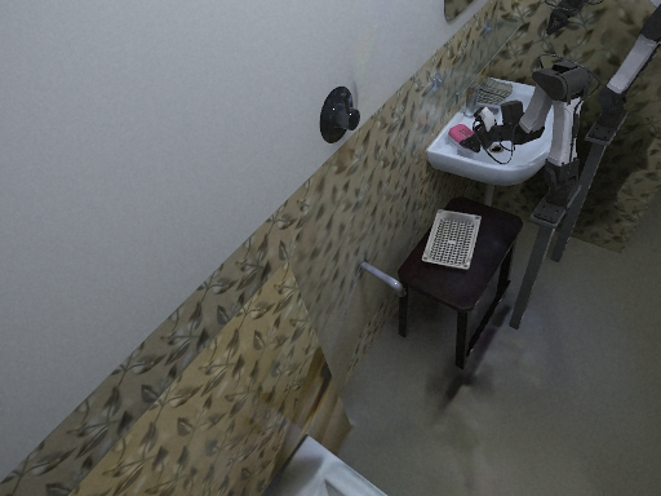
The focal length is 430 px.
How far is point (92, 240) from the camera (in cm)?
68.5
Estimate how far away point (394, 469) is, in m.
1.671
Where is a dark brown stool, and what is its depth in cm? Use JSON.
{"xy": [505, 234], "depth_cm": 168.6}
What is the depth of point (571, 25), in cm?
157.3
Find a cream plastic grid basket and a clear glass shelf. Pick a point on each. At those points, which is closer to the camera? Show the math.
Cream plastic grid basket: at (446, 234), depth ≈ 172.3 cm
Clear glass shelf: at (470, 71), depth ≈ 150.3 cm
Comparison: 150.3 < 172.3
Answer: clear glass shelf
